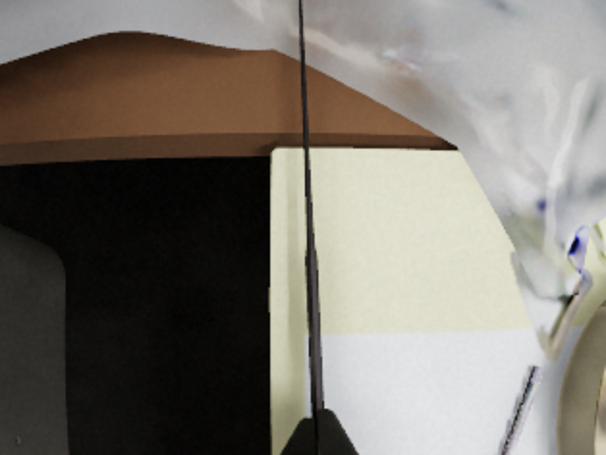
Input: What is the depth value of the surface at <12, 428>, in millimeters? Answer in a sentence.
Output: The distance between the lens and the surface at <12, 428> is 382 mm.
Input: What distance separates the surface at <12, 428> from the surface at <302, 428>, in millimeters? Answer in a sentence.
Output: The direct distance between the surface at <12, 428> and the surface at <302, 428> works out to 407 mm.
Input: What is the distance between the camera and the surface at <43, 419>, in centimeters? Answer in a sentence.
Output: The range from the camera to the surface at <43, 419> is 44.3 cm.
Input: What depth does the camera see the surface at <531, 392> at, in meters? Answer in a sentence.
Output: From the viewpoint of this photo, the surface at <531, 392> is 0.119 m away.
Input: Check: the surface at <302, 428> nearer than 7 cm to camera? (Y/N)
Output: N.
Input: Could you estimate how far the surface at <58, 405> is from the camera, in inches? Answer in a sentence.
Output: The surface at <58, 405> sits 19.0 in from the camera.
